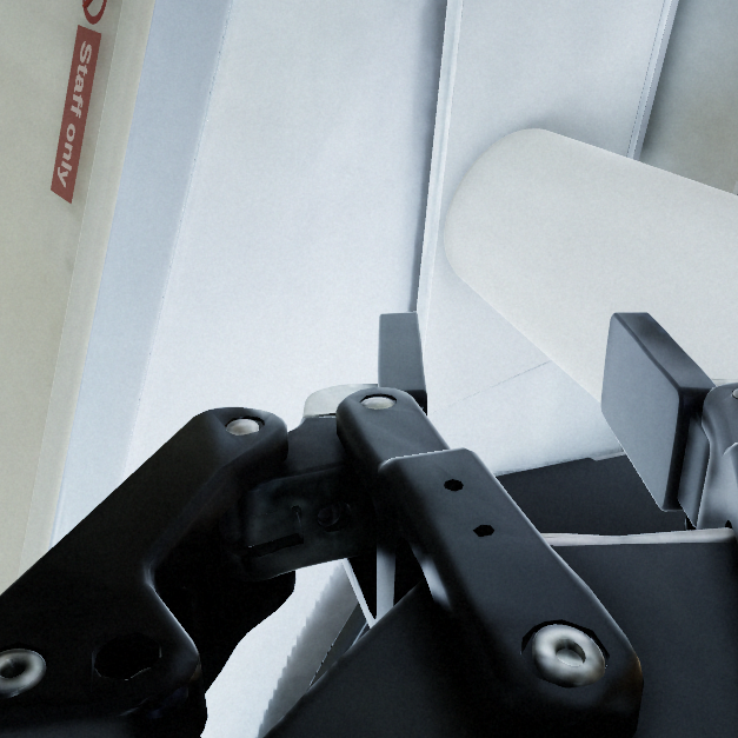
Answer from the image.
Do you think the spot at x=345, y=659 or the spot at x=736, y=376 is closer to the camera? Answer in a sentence. Answer: In the depth comparison of the spot at x=345, y=659 and the spot at x=736, y=376, the closer one is the spot at x=345, y=659.
Is the spot at x=195, y=544 located more distant from the camera compared to the spot at x=586, y=284? Answer: No
How much farther from the camera is the spot at x=438, y=113 than the spot at x=518, y=650? Answer in a sentence. Answer: The depth gap between the spot at x=518, y=650 and the farther spot at x=438, y=113 is 21.2 centimeters.
